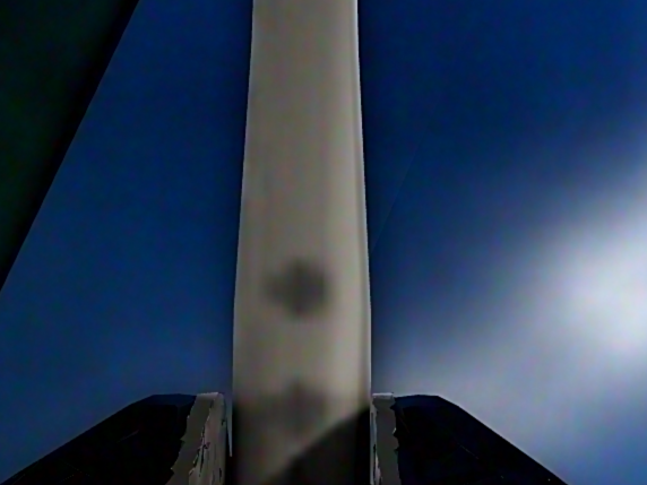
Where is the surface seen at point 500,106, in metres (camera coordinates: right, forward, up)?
(0.016, 0.113, 0.012)

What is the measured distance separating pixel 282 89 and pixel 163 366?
1.31 inches

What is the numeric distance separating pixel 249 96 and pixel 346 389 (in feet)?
0.070

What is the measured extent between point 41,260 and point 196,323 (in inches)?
0.58

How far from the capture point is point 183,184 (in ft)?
0.373

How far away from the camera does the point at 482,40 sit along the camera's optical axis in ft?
0.374

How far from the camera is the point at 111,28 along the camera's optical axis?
0.118m

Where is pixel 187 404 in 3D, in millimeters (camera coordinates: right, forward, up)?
(-8, 80, -10)

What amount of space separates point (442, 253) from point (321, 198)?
1.06 inches

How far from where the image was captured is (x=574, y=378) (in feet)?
0.361

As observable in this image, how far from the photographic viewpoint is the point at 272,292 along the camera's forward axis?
0.285ft

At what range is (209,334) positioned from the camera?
11.2cm

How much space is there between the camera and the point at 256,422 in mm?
86

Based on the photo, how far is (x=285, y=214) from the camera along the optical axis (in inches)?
3.45

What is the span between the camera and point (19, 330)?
0.113 meters

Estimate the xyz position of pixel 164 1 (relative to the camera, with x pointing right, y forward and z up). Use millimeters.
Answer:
(-14, 116, 21)
